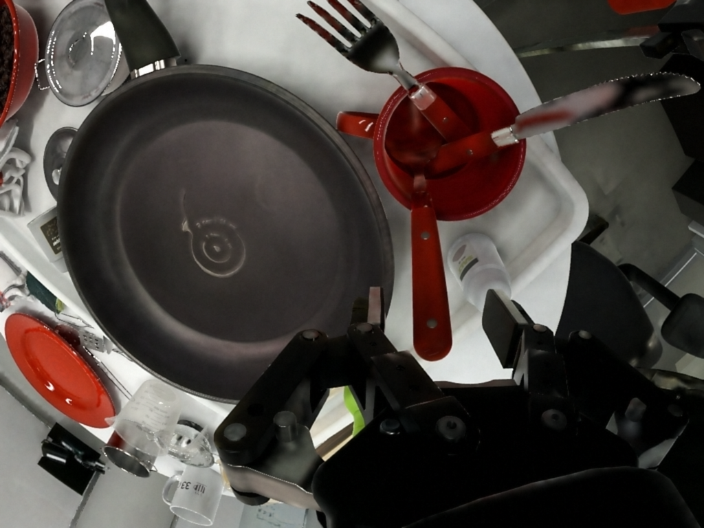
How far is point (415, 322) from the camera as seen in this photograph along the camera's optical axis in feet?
0.540

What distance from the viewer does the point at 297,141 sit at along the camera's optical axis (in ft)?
0.850

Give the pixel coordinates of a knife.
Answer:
[534,126]

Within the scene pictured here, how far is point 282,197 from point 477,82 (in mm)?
176

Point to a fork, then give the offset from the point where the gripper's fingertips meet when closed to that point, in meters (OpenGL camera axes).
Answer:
[381,52], offset (-0.026, 0.120, 0.022)

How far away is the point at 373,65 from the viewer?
6.00 inches

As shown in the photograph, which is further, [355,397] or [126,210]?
[126,210]

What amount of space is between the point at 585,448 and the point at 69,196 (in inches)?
14.76

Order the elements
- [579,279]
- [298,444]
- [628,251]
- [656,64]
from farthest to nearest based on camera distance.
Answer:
[628,251]
[656,64]
[579,279]
[298,444]

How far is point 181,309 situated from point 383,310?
285 mm

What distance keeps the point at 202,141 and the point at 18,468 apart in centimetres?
140.8

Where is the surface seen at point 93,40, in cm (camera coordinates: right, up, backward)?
(-20.8, 17.9, -19.0)

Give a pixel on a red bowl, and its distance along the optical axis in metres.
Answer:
[23,62], 0.189 metres

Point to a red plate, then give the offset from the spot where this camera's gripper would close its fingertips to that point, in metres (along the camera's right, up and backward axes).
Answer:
(29, 333), offset (-0.579, -0.097, -0.240)

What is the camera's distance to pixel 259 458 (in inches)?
2.95

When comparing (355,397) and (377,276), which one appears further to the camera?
(377,276)

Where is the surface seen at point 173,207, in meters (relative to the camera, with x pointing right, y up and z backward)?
(-0.162, 0.052, -0.292)

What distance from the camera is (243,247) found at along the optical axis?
1.007 ft

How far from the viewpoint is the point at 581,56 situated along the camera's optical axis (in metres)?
0.776

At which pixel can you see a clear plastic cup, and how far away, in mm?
(153,402), 377 mm

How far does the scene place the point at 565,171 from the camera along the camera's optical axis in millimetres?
236

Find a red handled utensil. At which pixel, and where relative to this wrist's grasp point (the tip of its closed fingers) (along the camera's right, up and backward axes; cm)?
(428, 288), offset (-0.3, 0.8, -0.1)

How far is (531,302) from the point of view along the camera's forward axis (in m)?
0.330
